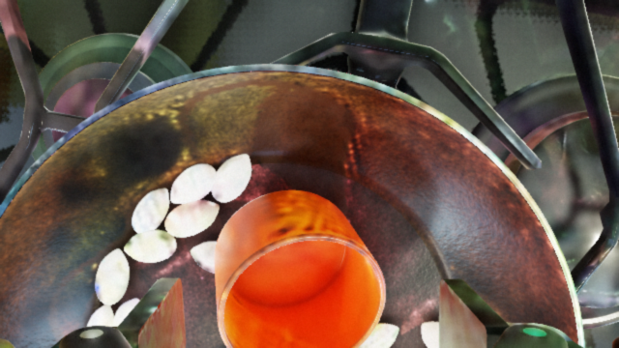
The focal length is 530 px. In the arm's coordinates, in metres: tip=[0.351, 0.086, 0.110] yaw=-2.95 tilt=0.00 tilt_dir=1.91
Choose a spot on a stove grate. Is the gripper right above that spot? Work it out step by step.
Stove grate: at (368, 58)
Where the gripper would land: (311, 266)
Error right in the image ~ 0.023 m
Error up in the image ~ 0.078 m
Image right, in the arm's axes = (cos(yaw), sin(yaw)) = (cos(-2.95), sin(-2.95)) = (-0.982, -0.190)
Image up, in the arm's axes = (-sin(yaw), cos(yaw)) = (0.190, -0.982)
Move = error right * image right + error up * image up = 0.023 * (-0.982, -0.190) + 0.078 * (0.190, -0.982) = (-0.008, -0.081) m
Goal = tip + move = (0.351, 0.086) + (-0.008, -0.081) = (0.343, 0.005) m
Distance to move = sqrt((-0.008)**2 + (-0.081)**2) = 0.081 m
Lined up (within 0.02 m)? 0.081 >= 0.02, so no
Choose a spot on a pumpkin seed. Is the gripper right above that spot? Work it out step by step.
Pumpkin seed: at (118, 269)
Where the gripper would land: (311, 266)
Error right in the image ~ -0.073 m
Error up in the image ~ -0.001 m
Image right, in the arm's axes = (cos(yaw), sin(yaw)) = (cos(-2.95), sin(-2.95)) = (-0.982, -0.190)
Image up, in the arm's axes = (-sin(yaw), cos(yaw)) = (0.190, -0.982)
Move = error right * image right + error up * image up = -0.073 * (-0.982, -0.190) + (-0.001) * (0.190, -0.982) = (0.071, 0.015) m
Goal = tip + move = (0.351, 0.086) + (0.071, 0.015) = (0.422, 0.101) m
Distance to move = sqrt(0.071**2 + 0.015**2) = 0.073 m
Lined up (within 0.02 m)? 0.073 >= 0.02, so no
